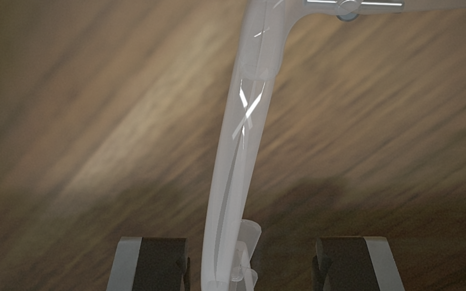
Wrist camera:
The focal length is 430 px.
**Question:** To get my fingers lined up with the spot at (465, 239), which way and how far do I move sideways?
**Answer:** 6.9cm right

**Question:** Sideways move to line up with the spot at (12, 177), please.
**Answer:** 6.5cm left

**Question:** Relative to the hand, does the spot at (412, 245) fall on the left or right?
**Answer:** Right

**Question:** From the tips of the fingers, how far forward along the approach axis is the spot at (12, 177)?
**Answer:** Around 2.2cm

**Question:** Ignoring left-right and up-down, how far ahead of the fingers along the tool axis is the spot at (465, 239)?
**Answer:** Around 2.2cm

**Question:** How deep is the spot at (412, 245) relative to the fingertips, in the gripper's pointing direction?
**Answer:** Around 2.2cm

